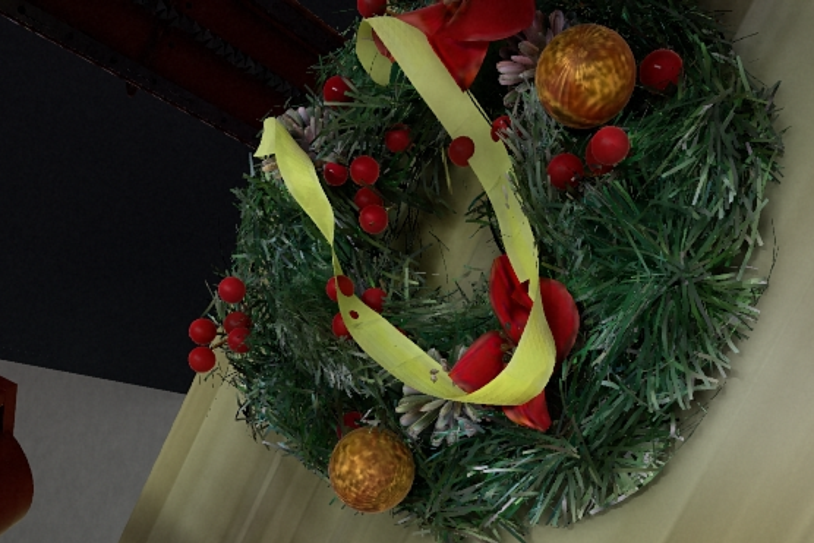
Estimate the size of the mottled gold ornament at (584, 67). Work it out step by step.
Actual size ≈ 4.0 cm
Edges: (584, 23), (584, 128)
Size in pixels = 128 − 23 = 105 px
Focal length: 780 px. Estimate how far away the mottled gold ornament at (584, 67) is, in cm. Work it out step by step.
Distance from the camera = focal length × actual size / size in pixels = 780 × 4.0 / 105 = 29.7 cm
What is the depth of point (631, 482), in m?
0.334
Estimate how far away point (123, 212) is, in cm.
139.5
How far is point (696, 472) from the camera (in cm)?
32.8
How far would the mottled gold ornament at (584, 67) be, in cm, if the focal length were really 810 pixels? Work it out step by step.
Distance from the camera = focal length × actual size / size in pixels = 810 × 4.0 / 105 = 30.9 cm
